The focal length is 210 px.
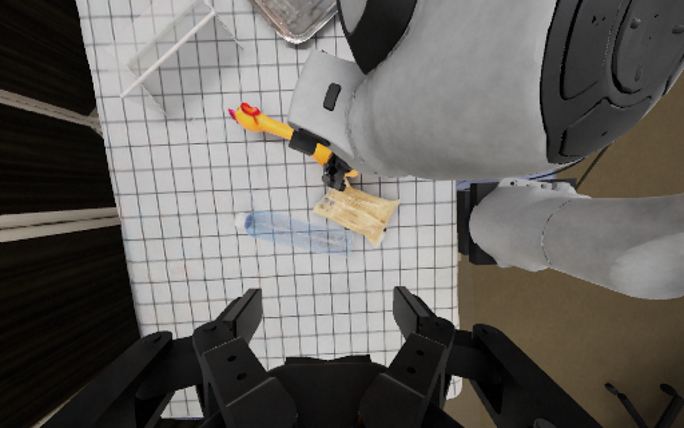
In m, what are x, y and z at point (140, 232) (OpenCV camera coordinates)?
(-0.420, 0.038, 0.439)

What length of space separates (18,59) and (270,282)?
1.12m

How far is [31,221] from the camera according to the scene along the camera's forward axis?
0.54m

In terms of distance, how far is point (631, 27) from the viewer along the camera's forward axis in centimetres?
5.4

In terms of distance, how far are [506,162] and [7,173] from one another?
1.09 m

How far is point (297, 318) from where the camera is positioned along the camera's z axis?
46.6cm

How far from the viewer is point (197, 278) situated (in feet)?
1.48

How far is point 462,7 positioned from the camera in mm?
69

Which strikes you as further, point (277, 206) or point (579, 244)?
point (277, 206)

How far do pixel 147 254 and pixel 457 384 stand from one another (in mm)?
752

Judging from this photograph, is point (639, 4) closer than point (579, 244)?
Yes

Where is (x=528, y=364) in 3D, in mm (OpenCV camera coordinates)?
(65, 52, 73)

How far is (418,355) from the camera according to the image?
70 millimetres

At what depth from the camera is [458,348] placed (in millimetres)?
89

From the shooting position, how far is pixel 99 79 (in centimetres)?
40.7

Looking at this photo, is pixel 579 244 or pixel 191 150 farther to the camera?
pixel 191 150

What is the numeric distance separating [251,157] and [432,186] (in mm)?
378

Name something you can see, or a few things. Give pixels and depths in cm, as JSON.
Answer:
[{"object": "clear blue plastic bottle", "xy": [331, 236], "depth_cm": 39.5}, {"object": "tan snack bag", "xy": [369, 211], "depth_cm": 41.2}, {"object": "orange rubber chicken", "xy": [263, 122], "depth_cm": 37.1}]
